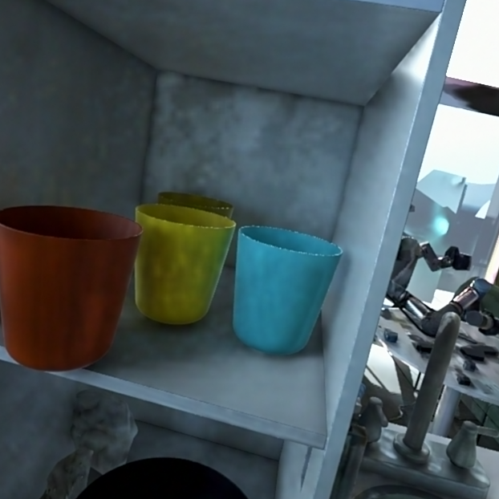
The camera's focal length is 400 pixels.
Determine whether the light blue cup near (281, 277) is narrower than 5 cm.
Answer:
no
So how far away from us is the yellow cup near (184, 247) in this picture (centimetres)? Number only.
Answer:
28.3
